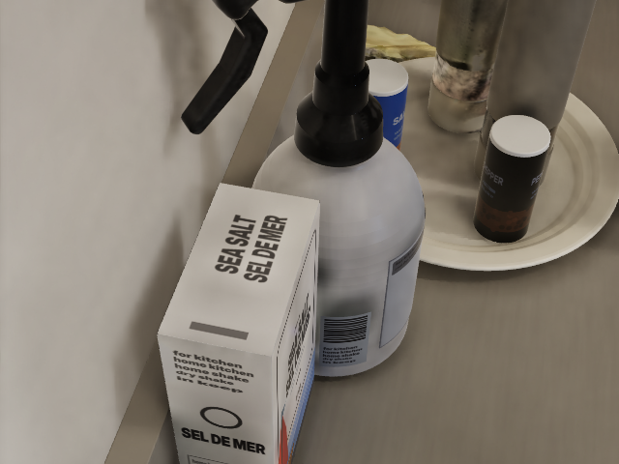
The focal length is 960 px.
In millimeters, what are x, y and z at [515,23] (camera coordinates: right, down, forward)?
(131, -133, 610)

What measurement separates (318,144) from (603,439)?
0.257m

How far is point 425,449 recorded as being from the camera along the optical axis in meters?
0.574

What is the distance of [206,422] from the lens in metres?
0.472

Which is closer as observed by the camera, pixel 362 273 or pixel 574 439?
pixel 362 273

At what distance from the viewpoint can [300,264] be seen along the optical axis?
0.453 metres

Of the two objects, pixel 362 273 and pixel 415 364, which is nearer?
pixel 362 273

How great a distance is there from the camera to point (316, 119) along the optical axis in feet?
1.620

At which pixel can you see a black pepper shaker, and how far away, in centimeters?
[505, 192], 64.2 centimeters

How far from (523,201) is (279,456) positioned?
0.847 feet

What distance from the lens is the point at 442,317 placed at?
0.639m

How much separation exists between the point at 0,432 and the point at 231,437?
0.159 meters

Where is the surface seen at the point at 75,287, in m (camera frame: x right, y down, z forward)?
(-0.094, 0.022, 0.384)

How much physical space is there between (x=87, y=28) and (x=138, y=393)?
0.208 metres

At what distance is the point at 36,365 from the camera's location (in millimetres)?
358

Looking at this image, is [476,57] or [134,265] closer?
[134,265]

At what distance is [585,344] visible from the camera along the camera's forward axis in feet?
2.056

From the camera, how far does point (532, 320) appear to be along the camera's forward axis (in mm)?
639
